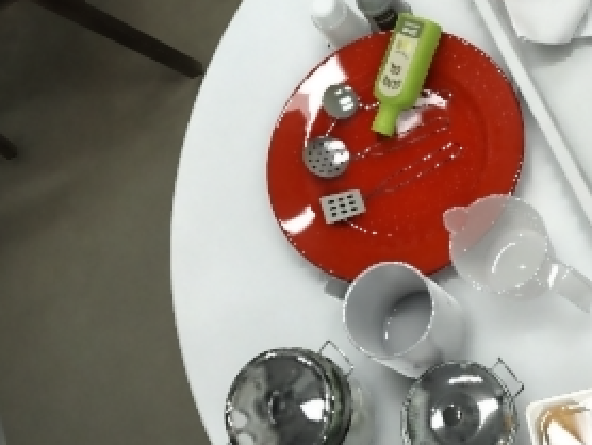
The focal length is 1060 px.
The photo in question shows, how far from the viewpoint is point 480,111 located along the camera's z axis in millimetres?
984

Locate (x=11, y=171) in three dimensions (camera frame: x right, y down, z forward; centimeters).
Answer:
(-57.7, -10.6, 220.4)

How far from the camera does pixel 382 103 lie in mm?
1011

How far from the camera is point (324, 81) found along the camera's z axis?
1.06m

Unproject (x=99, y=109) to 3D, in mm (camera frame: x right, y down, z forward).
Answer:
(-396, -229, 2158)

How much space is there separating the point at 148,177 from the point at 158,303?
0.25m

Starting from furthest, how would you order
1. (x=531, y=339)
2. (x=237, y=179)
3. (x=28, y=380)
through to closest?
(x=28, y=380), (x=237, y=179), (x=531, y=339)

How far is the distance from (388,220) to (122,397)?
106.0cm

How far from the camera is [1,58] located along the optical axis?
231.4 centimetres

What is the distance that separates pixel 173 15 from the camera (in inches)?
84.66

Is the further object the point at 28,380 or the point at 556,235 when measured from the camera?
the point at 28,380

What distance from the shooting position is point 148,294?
197.8cm

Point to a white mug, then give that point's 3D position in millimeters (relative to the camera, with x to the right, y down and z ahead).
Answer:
[407, 311], at (101, 80, 965)

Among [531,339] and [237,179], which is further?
[237,179]

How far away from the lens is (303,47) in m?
1.10

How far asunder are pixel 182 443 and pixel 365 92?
98.7 centimetres

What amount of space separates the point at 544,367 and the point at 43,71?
5.243 feet

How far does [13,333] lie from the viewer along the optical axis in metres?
2.08
